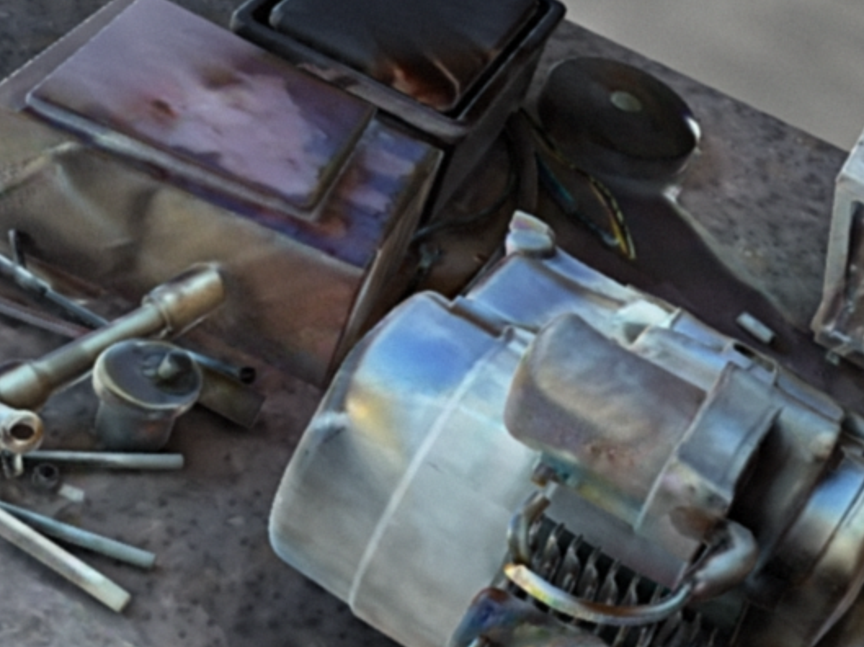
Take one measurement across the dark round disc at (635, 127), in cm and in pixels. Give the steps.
Actual size ≈ 11.7 cm
Opposite edges: (544, 81), (690, 155)
Size in the image = √((690 - 544)² + (155 - 81)²) = 164 px
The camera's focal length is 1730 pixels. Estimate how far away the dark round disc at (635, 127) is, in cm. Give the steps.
Distance from the camera = focal length · actual size / size in the image = 1730 · 11.7 / 164 = 123.4 cm
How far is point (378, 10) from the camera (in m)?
1.118
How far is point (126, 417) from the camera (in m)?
0.859
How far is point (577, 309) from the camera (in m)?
0.817
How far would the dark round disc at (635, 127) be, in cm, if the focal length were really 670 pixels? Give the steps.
Distance from the camera = focal length · actual size / size in the image = 670 · 11.7 / 164 = 47.8 cm
